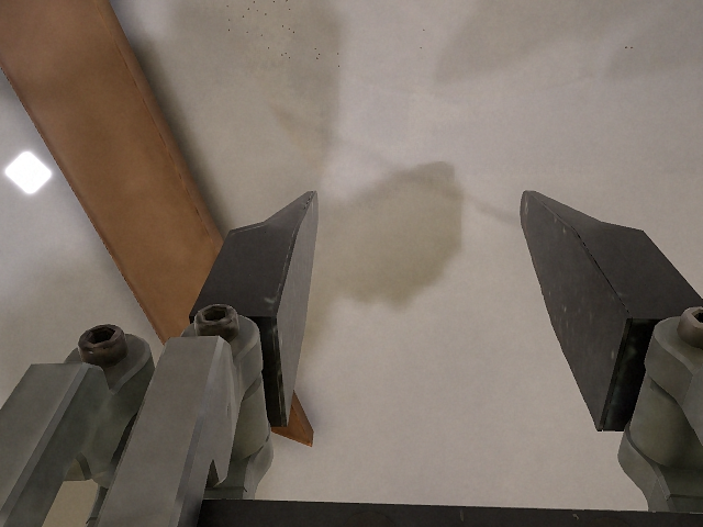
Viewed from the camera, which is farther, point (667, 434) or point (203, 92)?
point (203, 92)

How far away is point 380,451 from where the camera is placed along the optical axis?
9.64 inches

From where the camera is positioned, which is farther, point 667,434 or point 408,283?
point 408,283

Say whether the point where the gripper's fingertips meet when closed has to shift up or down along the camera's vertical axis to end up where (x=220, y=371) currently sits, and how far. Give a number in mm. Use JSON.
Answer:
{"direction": "down", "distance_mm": 25}

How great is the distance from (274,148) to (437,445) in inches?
5.45

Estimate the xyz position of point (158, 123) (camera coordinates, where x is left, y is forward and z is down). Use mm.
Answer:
(56, 172, -41)

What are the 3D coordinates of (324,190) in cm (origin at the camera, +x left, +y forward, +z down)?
(0.9, 18.9, -2.3)

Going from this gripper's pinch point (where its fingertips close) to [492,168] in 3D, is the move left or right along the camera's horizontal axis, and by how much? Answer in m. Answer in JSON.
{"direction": "right", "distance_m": 0.029}

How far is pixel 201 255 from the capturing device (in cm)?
19.1

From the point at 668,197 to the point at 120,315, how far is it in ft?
0.625

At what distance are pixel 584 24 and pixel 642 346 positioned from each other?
0.117 meters

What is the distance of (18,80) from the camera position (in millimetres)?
165

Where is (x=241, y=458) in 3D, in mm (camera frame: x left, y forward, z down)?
(14, 77, 25)

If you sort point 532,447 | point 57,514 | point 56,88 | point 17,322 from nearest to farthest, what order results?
point 56,88, point 17,322, point 532,447, point 57,514

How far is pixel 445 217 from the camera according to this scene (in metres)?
0.193

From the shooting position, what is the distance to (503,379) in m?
0.225

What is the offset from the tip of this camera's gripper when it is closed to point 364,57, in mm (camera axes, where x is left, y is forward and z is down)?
(12, 34, -45)

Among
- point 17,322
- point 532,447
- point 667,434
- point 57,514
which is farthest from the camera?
point 57,514

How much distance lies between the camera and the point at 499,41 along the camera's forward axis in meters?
0.166

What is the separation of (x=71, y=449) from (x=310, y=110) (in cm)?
13.8

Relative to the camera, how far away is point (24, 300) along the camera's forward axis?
21.1 cm

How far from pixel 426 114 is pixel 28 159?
0.409 ft

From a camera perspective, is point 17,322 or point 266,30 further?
point 17,322

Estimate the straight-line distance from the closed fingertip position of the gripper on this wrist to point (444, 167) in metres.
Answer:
0.054

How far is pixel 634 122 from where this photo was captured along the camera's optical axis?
17.7 centimetres

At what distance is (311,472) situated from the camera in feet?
0.825

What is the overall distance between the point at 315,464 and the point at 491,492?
77 mm
